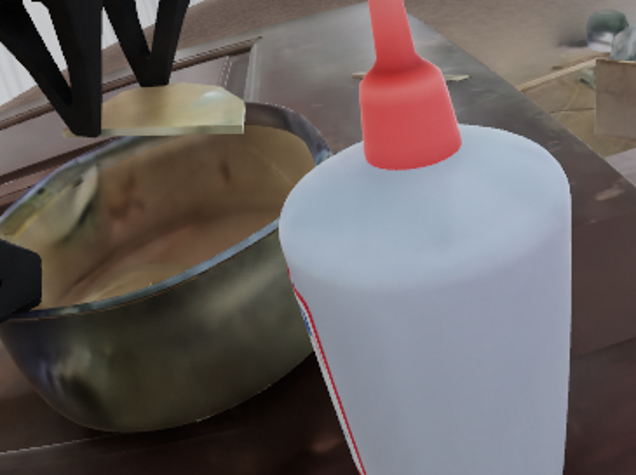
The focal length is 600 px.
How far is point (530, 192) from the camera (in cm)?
9.3
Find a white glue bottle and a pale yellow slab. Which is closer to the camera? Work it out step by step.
White glue bottle: pixel (462, 341), depth ≈ 9.3 cm
Pale yellow slab: pixel (223, 115), depth ≈ 19.6 cm
Comparison: 9.3 < 19.6
Closer: white glue bottle
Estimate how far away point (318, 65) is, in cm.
55.1
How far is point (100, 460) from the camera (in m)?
0.18
